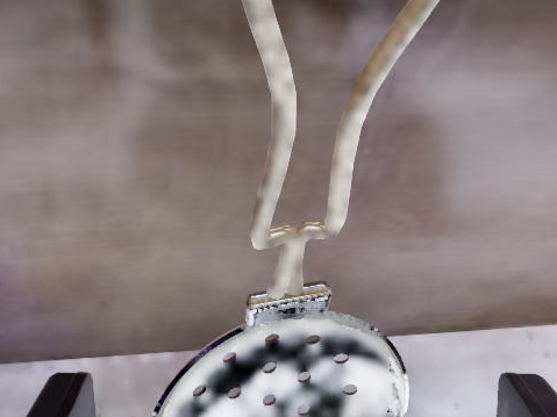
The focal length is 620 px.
**Question:** Can you estimate how far point (51,109) is from point (102,23)? (Unit: centimeters)
**Answer:** 2.3

**Question:** Which is more close to camera, point (102,23) or point (325,303)?
**Answer:** point (325,303)

**Question:** Compute the depth of point (122,192) in camera coordinates. (Unit: centimeters)
**Answer:** 14.5

**Question:** Between point (122,192) and point (294,28), how far is it? (Unit: centimeters)
**Answer:** 5.6

**Question:** how far away is point (219,306) from the camera in this shot
(Unit: centimeters)
**Answer:** 18.3

